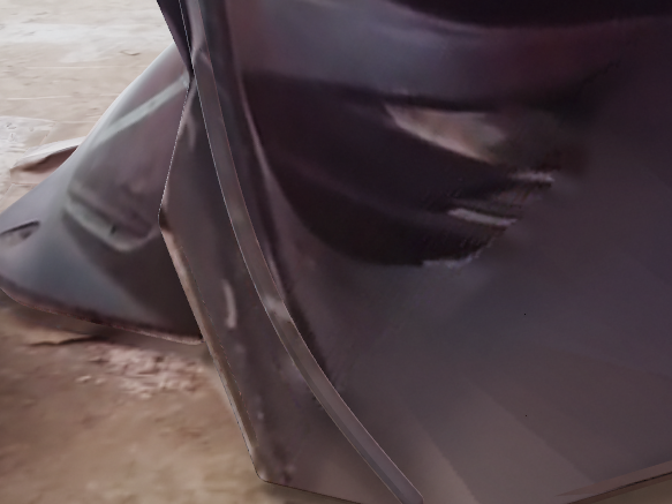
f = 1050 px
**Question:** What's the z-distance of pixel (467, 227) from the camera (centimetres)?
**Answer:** 52.8

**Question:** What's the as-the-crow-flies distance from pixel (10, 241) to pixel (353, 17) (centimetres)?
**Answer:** 25.9

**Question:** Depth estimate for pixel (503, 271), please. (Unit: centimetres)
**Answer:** 51.6

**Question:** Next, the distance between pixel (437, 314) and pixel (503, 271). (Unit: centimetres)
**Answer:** 4.3

